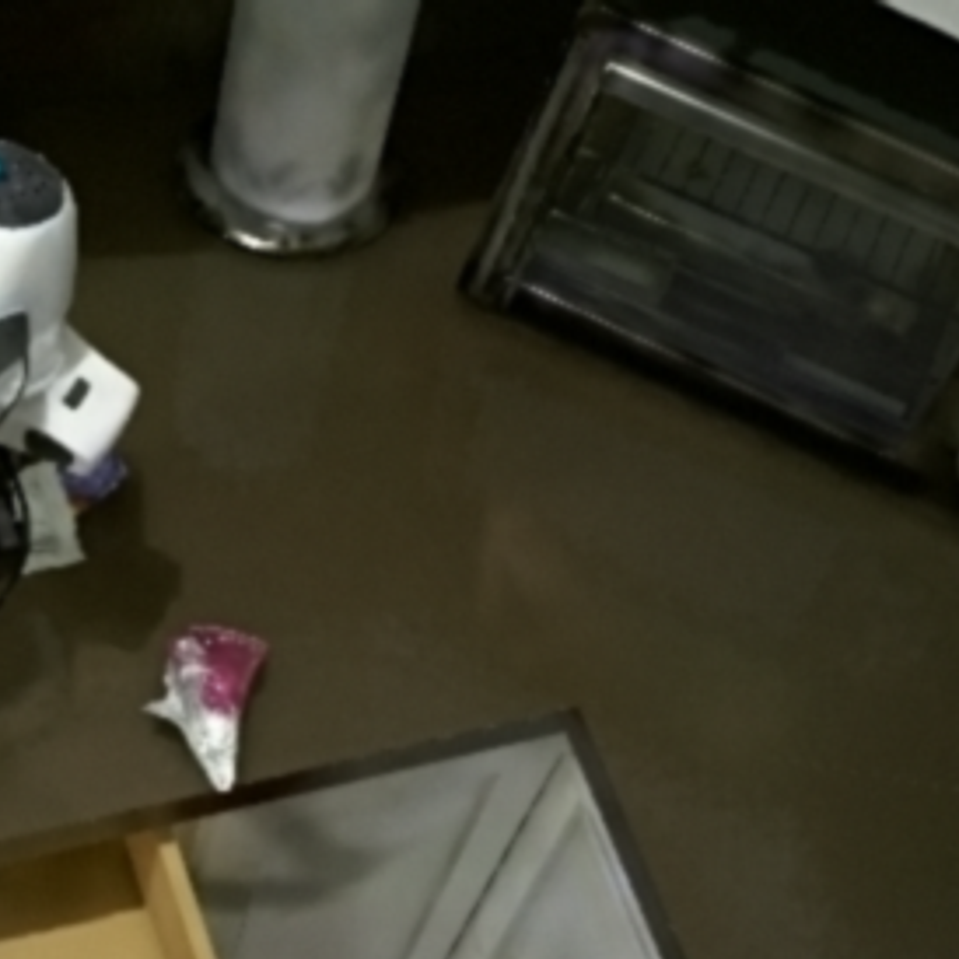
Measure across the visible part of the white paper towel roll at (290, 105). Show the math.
True size ≈ 12.6 cm
Endpoints: (221, 94), (387, 122)
Size in pixels = √((387 − 221)² + (122 − 94)²) = 168 px
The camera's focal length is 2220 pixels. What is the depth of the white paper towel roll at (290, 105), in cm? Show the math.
Depth = focal length × true size / size in pixels = 2220 × 12.6 / 168 = 166.5 cm
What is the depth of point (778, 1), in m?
1.546
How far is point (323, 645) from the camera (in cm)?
157.7
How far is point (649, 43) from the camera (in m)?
1.512
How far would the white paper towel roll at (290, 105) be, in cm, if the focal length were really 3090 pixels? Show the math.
Depth = focal length × true size / size in pixels = 3090 × 12.6 / 168 = 231.8 cm
